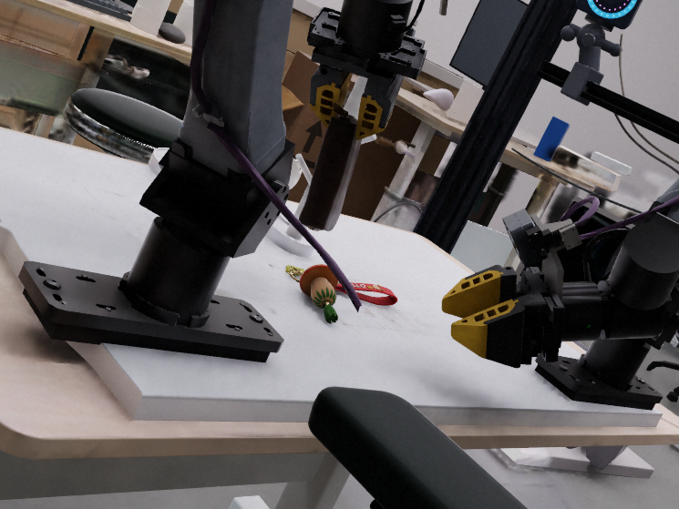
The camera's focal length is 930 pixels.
Estimate the distance from the camera to the brown zippered coin purse at (344,143). Reply in plain English.
The depth is 0.825 meters.

Please identify which of the mushroom keychain at (320,290) and pixel (594,50) is nearest the camera. Reply in plain English.
Looks like the mushroom keychain at (320,290).

What is the distance between the camera and pixel (439,478)? Reply in plain English.
About 0.539 meters from the camera.

